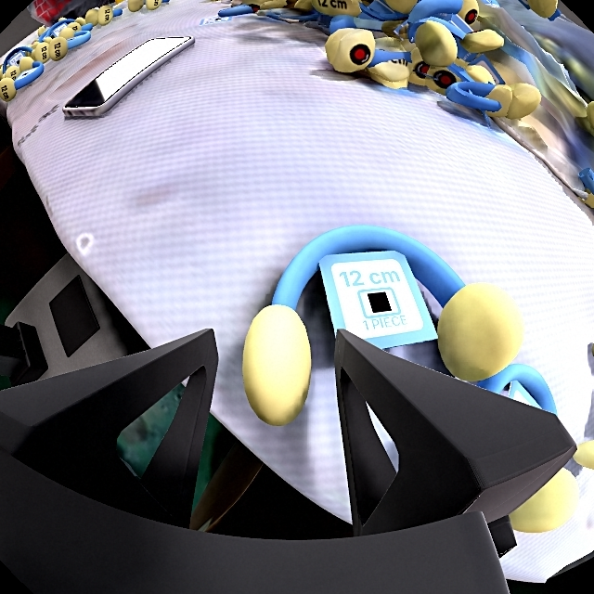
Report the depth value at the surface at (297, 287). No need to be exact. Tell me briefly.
I'd say 11 centimetres.

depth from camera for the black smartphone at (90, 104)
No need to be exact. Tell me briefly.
The camera is 16 centimetres from the black smartphone at (90, 104).

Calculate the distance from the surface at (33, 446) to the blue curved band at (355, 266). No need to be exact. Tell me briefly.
Around 12 centimetres, point to point.

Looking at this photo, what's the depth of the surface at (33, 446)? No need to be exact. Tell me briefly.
The surface at (33, 446) sits about 2 centimetres away.

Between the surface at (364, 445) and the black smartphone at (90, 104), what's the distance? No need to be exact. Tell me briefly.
Looks like 32 centimetres.

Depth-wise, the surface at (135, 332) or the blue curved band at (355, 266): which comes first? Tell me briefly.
Going with the blue curved band at (355, 266).

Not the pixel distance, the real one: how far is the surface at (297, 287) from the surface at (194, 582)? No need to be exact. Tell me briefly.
That's roughly 10 centimetres.

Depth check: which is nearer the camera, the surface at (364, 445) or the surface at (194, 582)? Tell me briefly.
the surface at (194, 582)

